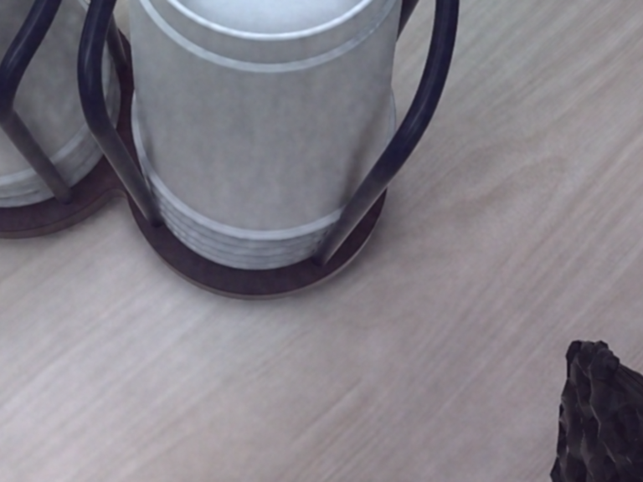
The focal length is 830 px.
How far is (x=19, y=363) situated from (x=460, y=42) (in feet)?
0.757

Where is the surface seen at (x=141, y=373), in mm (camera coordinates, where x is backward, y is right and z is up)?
(-326, -71, -52)

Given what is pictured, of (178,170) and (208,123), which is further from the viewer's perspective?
(178,170)

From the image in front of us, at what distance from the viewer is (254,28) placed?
0.178m

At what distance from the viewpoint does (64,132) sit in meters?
0.291

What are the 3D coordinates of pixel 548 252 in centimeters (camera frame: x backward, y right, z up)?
(-35.1, 9.5, -0.5)

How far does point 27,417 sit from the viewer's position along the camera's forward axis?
31.8 centimetres

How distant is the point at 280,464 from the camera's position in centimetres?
32.2

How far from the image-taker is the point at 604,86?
0.371 m

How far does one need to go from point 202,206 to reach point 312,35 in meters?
0.102

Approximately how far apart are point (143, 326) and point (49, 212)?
2.30 inches

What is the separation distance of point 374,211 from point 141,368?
112 millimetres

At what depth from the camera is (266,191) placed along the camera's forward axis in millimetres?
241

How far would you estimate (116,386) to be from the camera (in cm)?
32.4

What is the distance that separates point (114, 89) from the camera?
32.0cm

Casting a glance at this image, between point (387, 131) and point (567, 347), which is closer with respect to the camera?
point (387, 131)

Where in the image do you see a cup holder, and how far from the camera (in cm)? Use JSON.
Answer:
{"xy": [65, 210], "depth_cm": 32.5}

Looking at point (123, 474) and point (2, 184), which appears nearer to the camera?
point (2, 184)
